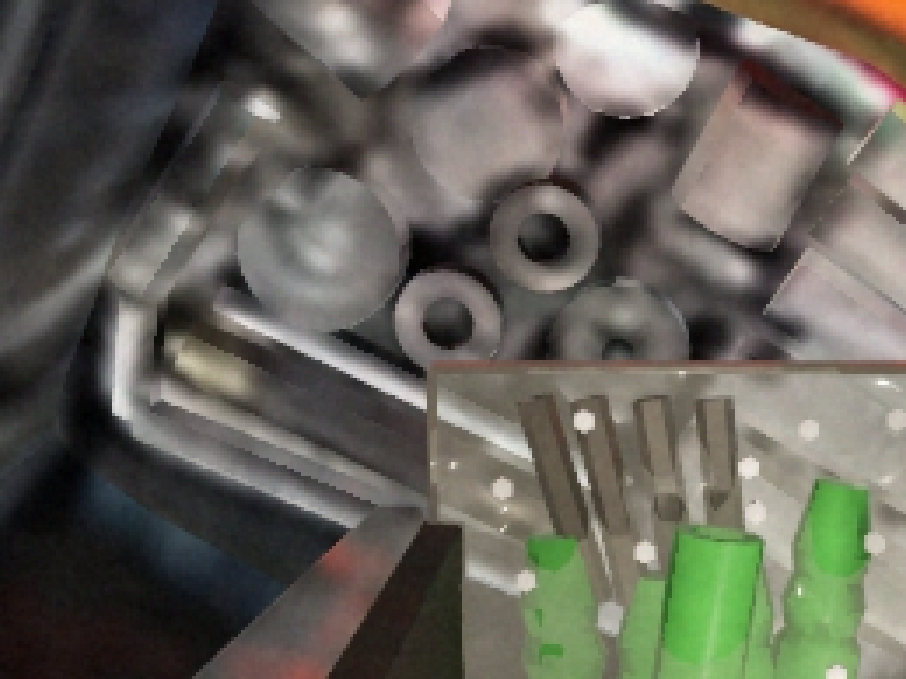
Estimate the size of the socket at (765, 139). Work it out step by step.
Real size ≈ 1.4 cm
Opposite edges: (714, 230), (794, 91)
Size in the image = √((794 - 714)² + (230 - 91)²) = 160 px
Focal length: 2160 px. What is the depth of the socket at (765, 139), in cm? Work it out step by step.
Depth = focal length · real size / size in the image = 2160 · 1.4 / 160 = 18.9 cm
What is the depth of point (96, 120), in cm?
17.1
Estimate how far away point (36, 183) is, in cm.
16.5
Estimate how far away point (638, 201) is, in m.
0.20
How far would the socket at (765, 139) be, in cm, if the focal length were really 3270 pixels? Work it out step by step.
Depth = focal length · real size / size in the image = 3270 · 1.4 / 160 = 28.6 cm
